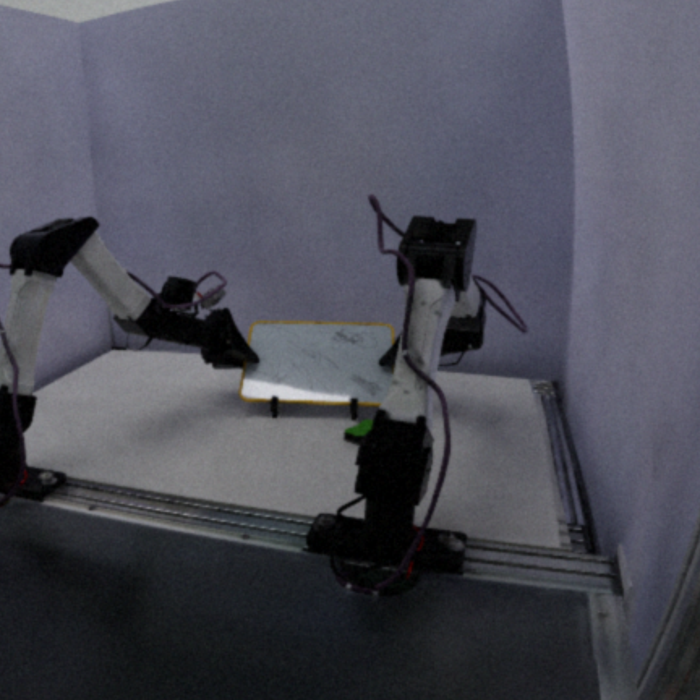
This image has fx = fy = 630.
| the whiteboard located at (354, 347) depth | 50.4 inches |
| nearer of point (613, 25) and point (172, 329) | Point (613, 25) |
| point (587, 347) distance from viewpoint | 47.1 inches |
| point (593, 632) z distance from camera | 24.2 inches |
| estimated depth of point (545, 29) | 49.9 inches |
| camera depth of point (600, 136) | 40.7 inches |
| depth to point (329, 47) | 54.0 inches |
